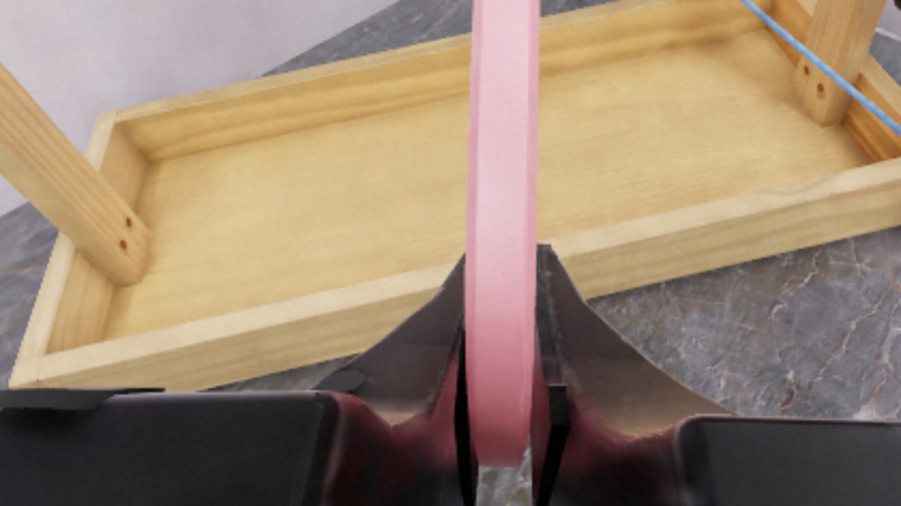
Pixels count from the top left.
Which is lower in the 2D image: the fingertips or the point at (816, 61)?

the fingertips

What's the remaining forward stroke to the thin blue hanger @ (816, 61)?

20.8 centimeters

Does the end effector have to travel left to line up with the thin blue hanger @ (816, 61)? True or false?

false

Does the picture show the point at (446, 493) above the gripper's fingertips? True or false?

false

